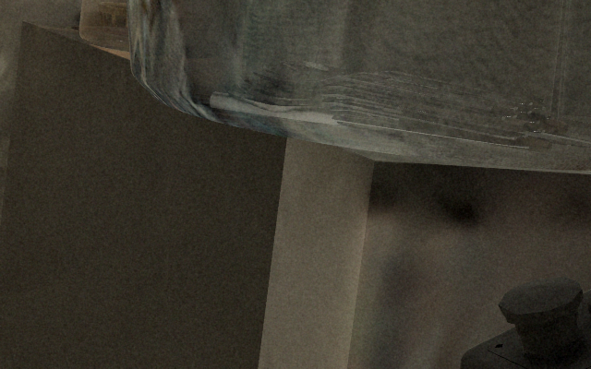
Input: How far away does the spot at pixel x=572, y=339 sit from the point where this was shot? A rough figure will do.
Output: 101 centimetres.
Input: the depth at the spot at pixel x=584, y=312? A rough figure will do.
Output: 105 centimetres.
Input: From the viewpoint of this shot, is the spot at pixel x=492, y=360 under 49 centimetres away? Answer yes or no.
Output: No.
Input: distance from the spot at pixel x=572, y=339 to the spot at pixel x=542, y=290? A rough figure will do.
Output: 3 centimetres.
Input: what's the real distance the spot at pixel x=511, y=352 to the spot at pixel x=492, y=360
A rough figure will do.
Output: 1 centimetre.
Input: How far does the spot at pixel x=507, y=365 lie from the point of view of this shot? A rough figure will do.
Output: 101 centimetres.
